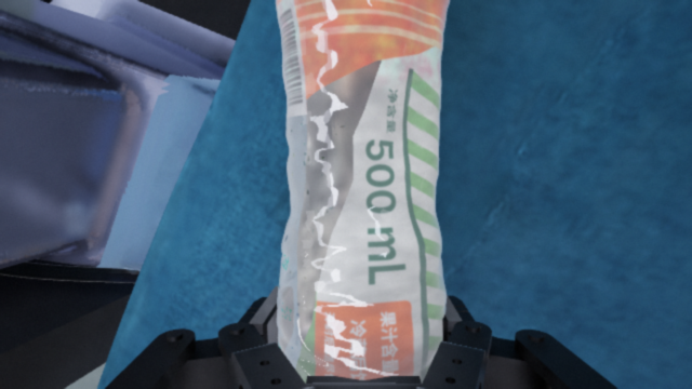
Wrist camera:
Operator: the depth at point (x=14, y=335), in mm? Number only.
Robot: 431
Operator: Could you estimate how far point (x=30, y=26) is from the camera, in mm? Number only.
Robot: 388
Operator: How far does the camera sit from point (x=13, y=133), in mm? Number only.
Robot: 340
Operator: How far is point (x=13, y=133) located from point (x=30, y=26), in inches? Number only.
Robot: 4.6
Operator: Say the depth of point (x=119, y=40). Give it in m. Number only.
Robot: 0.516
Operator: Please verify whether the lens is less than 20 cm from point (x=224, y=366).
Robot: Yes.
